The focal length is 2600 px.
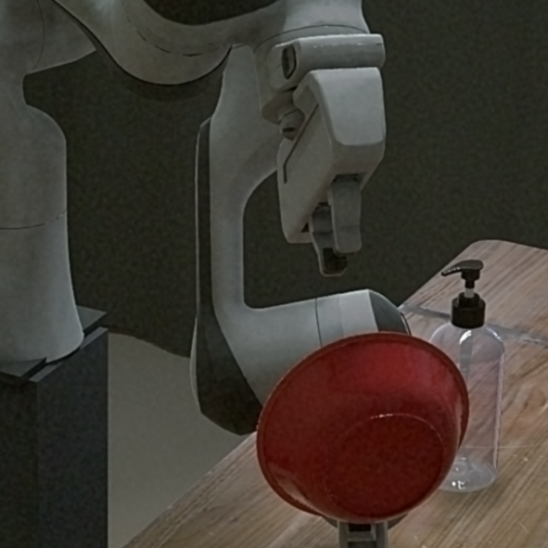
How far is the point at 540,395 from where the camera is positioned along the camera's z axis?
251.7cm

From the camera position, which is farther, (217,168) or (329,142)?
(217,168)

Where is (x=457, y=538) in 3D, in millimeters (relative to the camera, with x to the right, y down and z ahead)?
(159, 229, 2257)

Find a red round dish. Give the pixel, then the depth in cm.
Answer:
[398,444], 186.9 cm

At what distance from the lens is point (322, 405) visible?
6.099 ft

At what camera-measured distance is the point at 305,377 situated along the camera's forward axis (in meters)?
1.873

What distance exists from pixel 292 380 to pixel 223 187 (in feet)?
0.934

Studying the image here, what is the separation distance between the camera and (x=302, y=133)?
190.8 centimetres

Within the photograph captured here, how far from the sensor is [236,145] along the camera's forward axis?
210.7 cm

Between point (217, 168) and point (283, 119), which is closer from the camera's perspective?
point (283, 119)

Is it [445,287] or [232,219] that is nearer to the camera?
[232,219]

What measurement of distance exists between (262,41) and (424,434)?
0.310 meters

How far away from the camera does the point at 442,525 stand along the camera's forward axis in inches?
89.65

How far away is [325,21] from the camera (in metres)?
1.892

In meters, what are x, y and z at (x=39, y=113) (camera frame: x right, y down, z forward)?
(-0.226, -0.155, 2.505)

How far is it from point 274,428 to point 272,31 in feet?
0.949

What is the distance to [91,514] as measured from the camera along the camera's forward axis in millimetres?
2684

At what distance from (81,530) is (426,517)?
50.9cm
